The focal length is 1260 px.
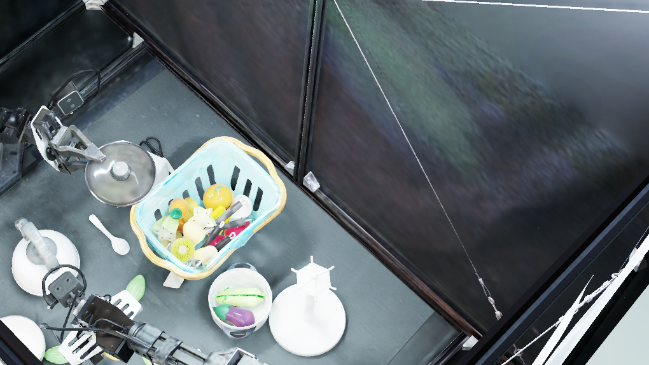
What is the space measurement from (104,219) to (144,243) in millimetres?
187

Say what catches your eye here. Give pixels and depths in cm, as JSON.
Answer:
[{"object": "light blue basket", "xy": [177, 182], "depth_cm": 231.5}, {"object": "toy spoon", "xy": [120, 247], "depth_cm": 235.7}, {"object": "pot lid", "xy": [133, 184], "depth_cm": 212.6}, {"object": "white round stand", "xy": [294, 327], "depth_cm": 230.5}, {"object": "white rounded container", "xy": [68, 252], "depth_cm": 229.6}]

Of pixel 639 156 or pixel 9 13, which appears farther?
pixel 9 13

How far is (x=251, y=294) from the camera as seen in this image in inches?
91.14

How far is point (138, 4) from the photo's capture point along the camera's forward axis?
2495 millimetres

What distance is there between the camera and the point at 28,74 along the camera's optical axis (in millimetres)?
2524

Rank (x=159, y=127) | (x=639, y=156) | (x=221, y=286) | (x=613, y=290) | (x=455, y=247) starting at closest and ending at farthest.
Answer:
(x=613, y=290) → (x=639, y=156) → (x=455, y=247) → (x=221, y=286) → (x=159, y=127)

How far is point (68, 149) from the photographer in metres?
2.124

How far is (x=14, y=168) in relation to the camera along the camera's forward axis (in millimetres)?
2387

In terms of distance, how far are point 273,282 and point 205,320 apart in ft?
0.483

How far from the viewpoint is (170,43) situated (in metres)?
2.506

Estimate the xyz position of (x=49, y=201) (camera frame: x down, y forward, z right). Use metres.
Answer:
(0.036, 2.402, -0.526)

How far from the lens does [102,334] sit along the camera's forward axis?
6.365ft

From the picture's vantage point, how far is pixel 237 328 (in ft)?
7.395

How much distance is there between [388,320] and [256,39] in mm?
577

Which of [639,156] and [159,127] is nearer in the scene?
[639,156]

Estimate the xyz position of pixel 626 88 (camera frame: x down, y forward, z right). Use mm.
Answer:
(-112, 1515, 360)

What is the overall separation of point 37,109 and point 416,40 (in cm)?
98.7
